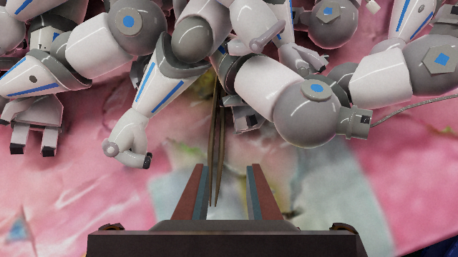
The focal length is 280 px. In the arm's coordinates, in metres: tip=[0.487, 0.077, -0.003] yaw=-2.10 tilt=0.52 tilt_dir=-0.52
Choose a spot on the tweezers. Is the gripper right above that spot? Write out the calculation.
Tweezers: at (210, 158)
Where the gripper would land: (228, 185)
Offset right in the image ≈ -0.013 m
Offset up in the image ≈ 0.018 m
Image right, in the arm's axes = (cos(yaw), sin(yaw)) = (cos(-2.10), sin(-2.10)) = (-0.505, -0.863)
Image up, in the arm's axes = (-sin(yaw), cos(yaw)) = (0.863, -0.505)
Move = offset right × image right + offset up × image up = -0.013 × (-0.505, -0.863) + 0.018 × (0.863, -0.505) = (0.022, 0.002) m
Target = tip + move = (0.487, 0.077) + (0.022, 0.002) = (0.509, 0.079) m
Distance to move = √(0.022² + 0.002²) = 0.022 m
Lined up (within 0.02 m)? 0.022 ≥ 0.02, so no
